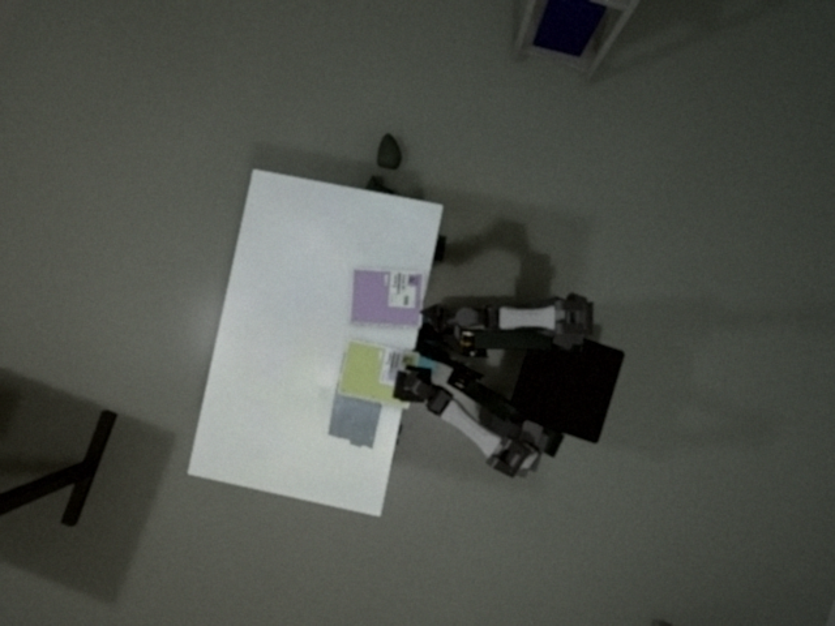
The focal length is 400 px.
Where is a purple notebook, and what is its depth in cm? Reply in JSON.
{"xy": [385, 291], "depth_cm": 144.8}
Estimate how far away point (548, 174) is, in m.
2.192
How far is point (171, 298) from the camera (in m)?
2.237
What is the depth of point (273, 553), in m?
2.170
